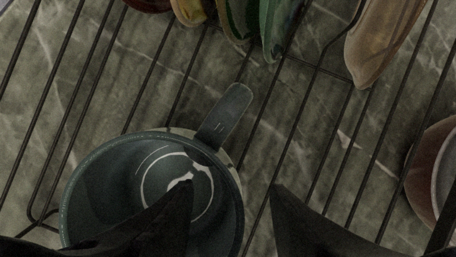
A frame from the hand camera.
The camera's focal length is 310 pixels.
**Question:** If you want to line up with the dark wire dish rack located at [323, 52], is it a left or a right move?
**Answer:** Right.

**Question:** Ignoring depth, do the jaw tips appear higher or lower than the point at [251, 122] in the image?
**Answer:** The jaw tips are lower in the image.

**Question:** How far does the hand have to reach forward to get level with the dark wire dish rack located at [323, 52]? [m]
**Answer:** 0.121 m in the pointing direction.

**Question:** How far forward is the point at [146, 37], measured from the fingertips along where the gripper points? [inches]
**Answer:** Roughly 6.0 in.

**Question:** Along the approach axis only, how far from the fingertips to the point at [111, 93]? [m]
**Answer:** 0.117 m ahead.

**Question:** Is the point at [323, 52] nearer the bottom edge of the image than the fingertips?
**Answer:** No.

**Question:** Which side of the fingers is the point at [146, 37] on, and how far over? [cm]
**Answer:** Maybe 7.1 cm to the left.

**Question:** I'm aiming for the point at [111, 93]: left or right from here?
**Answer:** Looks like left.

